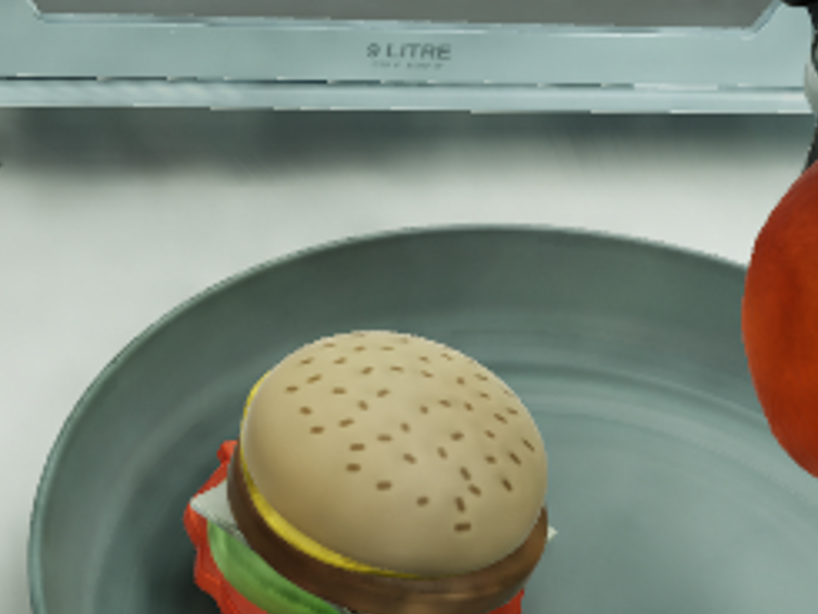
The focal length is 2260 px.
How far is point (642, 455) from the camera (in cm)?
58.1
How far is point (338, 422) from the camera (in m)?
0.476
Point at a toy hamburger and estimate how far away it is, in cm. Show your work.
Location: (362, 488)
Edge pixels: (240, 435), (524, 592)
Span in the image = sqrt((524 - 240)^2 + (592 - 435)^2) = 325 px
True span ≈ 7.1 cm
Distance from the camera = focal length * true span / span in the image = 2260 * 7.1 / 325 = 49.4 cm
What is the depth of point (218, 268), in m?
0.621
